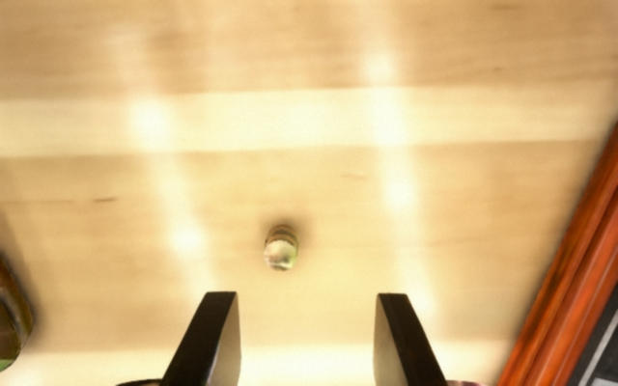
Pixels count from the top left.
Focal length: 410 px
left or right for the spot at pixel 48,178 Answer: left
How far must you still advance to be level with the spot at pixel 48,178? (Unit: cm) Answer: 10.2 centimeters
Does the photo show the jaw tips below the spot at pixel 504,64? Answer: yes
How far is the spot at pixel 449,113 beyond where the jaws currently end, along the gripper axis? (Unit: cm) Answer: 10.3 centimeters
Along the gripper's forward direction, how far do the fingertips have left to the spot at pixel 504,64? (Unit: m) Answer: 0.104 meters
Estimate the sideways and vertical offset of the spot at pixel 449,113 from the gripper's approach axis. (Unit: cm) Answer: right 6.4 centimeters; up 4.2 centimeters
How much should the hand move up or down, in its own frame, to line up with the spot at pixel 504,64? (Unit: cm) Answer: up 6.3 centimeters
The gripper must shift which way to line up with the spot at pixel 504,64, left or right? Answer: right
